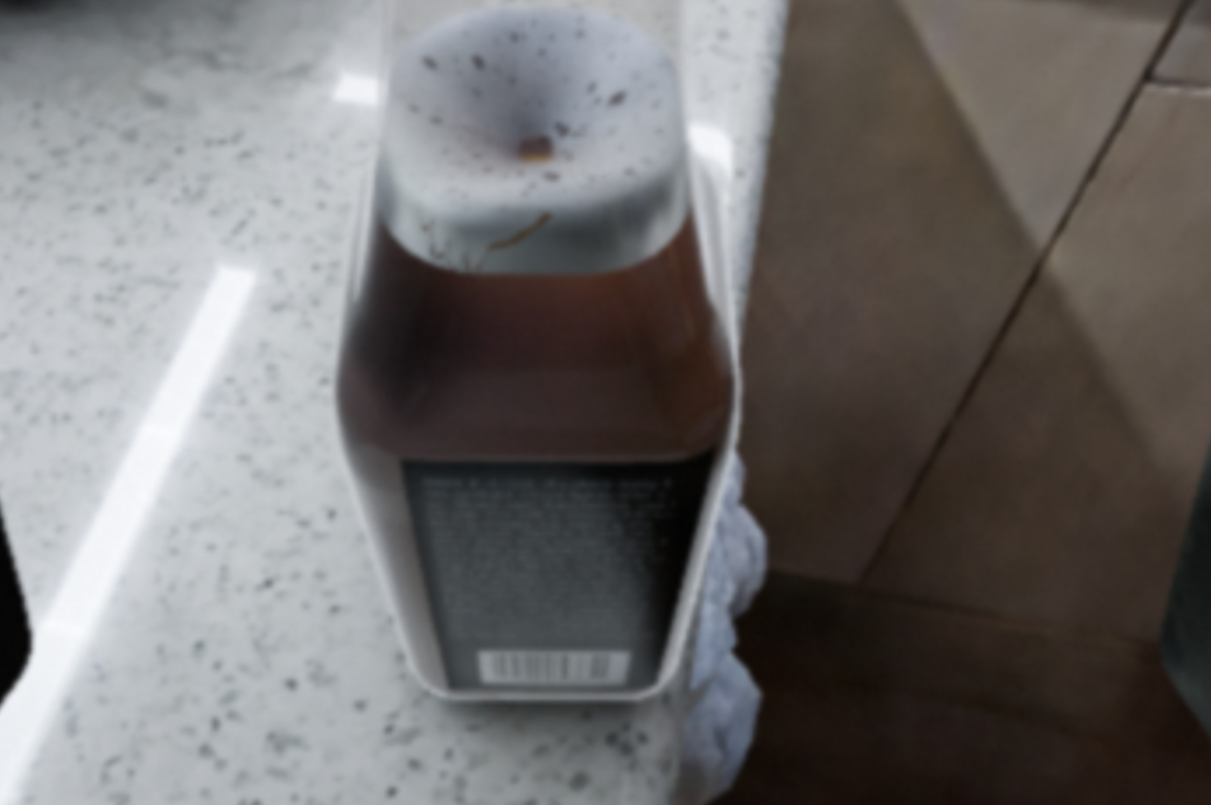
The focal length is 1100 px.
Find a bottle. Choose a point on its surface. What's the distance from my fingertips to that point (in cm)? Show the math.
Where the fingertips would meet: pixel (586, 455), depth ≈ 9.3 cm
Bottle: pixel (516, 460), depth ≈ 16.3 cm
Forward = object depth - fingertip depth = 16.3 - 9.3 = 7.0 cm
Right of the fingertips ≈ -1.0 cm
Down from the fingertips ≈ 0.6 cm
Total distance = √(forward² + right² + down²) = √(7.0² + (-1.0)² + 0.6²) = 7.1 cm
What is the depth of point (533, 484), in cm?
16.7
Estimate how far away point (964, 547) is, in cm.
98.3
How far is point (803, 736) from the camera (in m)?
1.11
